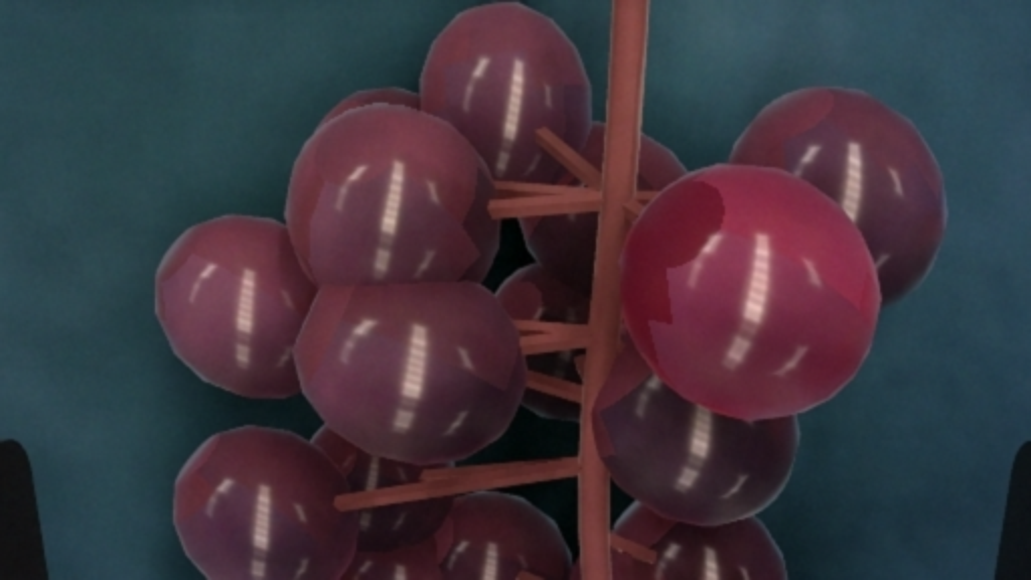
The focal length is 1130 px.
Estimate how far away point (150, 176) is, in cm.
12.4
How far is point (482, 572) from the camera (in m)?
0.122
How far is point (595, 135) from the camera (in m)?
0.111
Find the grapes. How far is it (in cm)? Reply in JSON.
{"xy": [699, 303], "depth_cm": 7.5}
